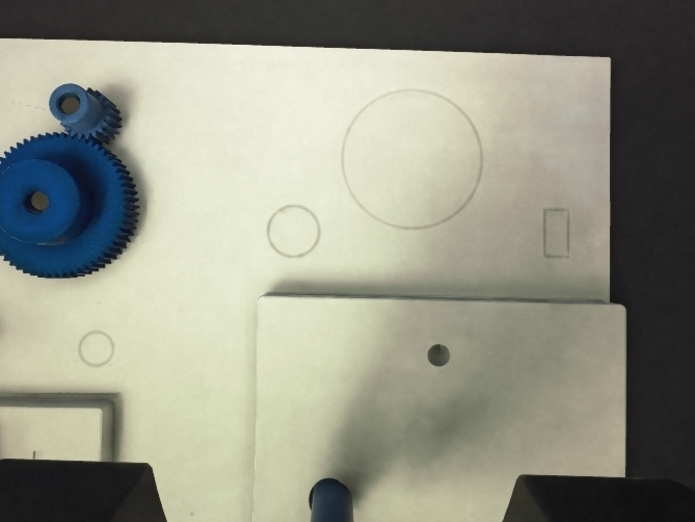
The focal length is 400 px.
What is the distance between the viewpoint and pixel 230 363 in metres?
0.176

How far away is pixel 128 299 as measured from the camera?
176mm

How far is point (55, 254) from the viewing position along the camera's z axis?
0.166 m

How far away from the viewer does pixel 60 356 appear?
0.174 meters

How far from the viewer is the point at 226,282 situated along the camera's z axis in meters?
0.177

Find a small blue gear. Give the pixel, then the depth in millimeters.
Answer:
(94, 108), 162 millimeters

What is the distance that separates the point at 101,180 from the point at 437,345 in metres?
0.160

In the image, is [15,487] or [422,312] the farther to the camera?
[422,312]

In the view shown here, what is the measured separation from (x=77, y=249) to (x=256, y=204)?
0.076 meters

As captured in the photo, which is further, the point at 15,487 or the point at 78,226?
the point at 78,226

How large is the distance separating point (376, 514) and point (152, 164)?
6.90 inches

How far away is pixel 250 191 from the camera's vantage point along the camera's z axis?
7.05 inches

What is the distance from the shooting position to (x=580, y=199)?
184mm

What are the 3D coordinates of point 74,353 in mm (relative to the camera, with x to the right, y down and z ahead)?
(-120, 40, 174)

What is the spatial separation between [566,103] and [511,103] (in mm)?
25

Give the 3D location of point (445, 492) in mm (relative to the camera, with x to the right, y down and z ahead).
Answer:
(39, 93, 163)

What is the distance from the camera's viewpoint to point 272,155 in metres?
0.180
